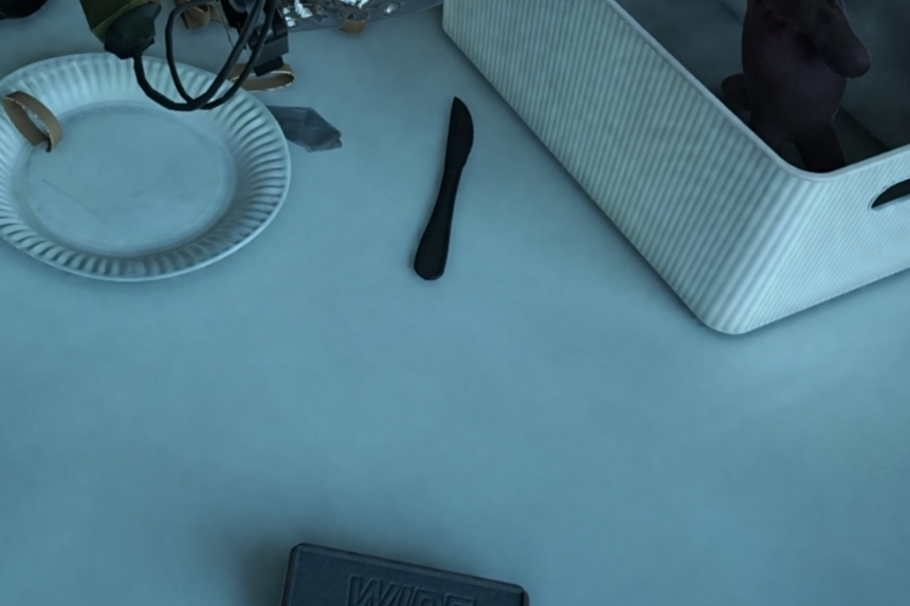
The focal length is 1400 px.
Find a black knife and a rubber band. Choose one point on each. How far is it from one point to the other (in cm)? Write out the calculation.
Black knife: pixel (430, 245), depth: about 93.2 cm
Rubber band: pixel (30, 103), depth: about 95.2 cm
Gap across the image: about 28.7 cm
Depth gap = 95.2 - 93.2 = 2.0 cm
Total distance = sqrt(gap across the image^2 + depth gap^2) = sqrt(28.7^2 + 2.0^2) = 28.8 cm
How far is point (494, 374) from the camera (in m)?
0.86
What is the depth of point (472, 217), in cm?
96.0
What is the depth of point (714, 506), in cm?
80.6
